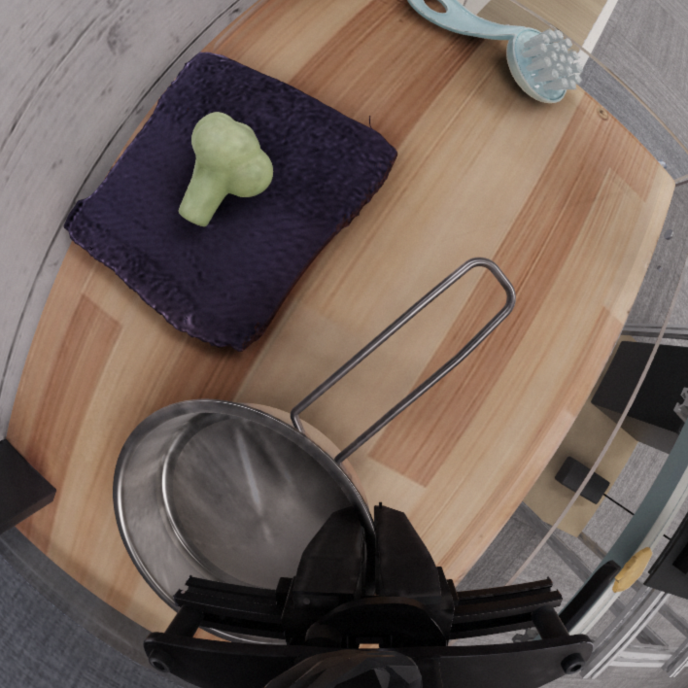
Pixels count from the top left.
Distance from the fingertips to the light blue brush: 0.20 m.
